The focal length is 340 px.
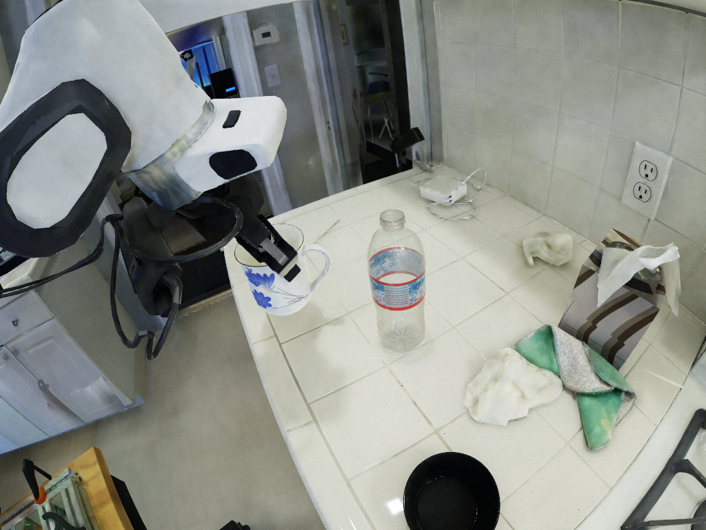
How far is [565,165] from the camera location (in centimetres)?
53.1

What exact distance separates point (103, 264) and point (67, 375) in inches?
25.68

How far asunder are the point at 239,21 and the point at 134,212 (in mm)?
1446

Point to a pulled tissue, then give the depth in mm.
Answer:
[611,268], 287 mm

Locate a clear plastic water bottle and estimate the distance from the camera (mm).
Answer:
(403, 277), 335 mm

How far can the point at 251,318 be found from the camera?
51.5cm

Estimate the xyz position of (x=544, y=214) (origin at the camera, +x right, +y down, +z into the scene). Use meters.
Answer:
(0.405, -0.106, 0.627)

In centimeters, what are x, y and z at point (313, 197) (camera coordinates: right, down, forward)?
(-22.5, -38.5, 187.3)

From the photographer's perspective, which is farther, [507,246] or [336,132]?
[336,132]

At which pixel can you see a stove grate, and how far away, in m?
[656, 493], 0.201 m

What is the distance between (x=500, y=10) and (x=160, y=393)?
1.989m

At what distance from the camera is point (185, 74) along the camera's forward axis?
0.191m

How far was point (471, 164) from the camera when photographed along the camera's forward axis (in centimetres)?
78.2

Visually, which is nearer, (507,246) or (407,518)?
(407,518)

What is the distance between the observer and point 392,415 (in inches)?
14.23

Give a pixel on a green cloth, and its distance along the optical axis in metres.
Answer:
(597, 415), 0.288 metres

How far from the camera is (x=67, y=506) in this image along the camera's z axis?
0.300m

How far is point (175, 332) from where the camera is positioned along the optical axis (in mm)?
1796

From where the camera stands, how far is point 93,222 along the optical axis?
1.331 m

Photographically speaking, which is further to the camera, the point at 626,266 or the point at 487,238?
the point at 487,238

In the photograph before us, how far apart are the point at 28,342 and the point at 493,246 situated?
1.621 metres
